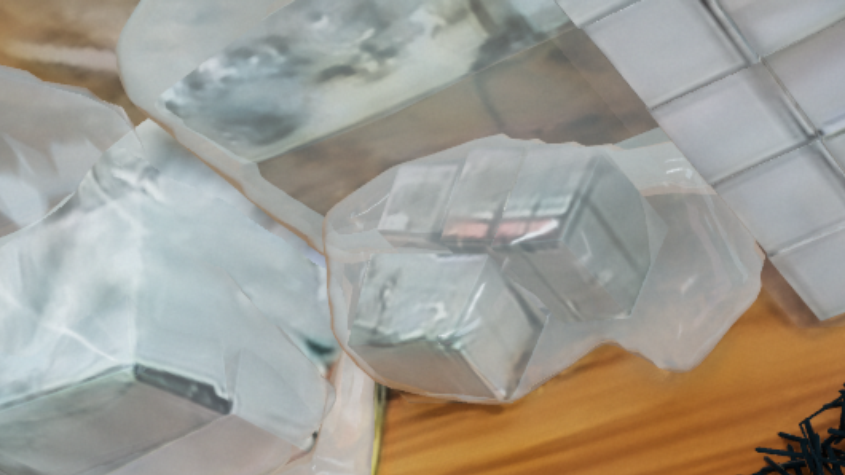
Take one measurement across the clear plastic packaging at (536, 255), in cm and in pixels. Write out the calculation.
Physical size ~ 8.6 cm
Edge pixels: (519, 156), (557, 374)
Apparent size = sqrt((557 - 519)**2 + (374 - 156)**2) = 221 px
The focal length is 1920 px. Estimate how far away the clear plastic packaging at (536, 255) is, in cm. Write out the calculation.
Depth = focal length * physical size / apparent size = 1920 * 8.6 / 221 = 74.7 cm
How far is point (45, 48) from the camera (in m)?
0.986
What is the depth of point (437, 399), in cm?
78.7
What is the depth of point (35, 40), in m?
0.983
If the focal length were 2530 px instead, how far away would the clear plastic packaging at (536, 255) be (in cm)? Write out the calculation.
Depth = focal length * physical size / apparent size = 2530 * 8.6 / 221 = 98.5 cm
